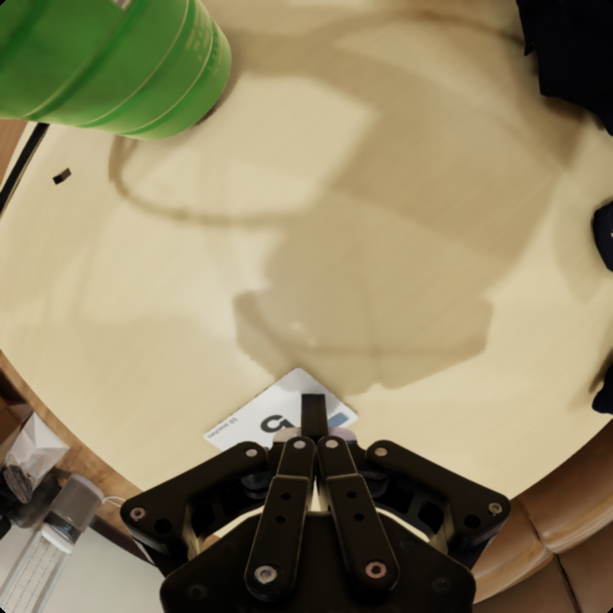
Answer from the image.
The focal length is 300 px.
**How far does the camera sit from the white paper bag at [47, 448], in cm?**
~82.8 cm

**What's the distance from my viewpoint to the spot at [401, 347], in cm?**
~14.0 cm

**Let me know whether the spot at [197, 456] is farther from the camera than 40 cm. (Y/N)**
N

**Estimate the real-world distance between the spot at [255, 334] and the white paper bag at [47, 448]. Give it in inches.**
~56.4 in

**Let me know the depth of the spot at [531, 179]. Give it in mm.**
~105 mm

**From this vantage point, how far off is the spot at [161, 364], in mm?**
~151 mm

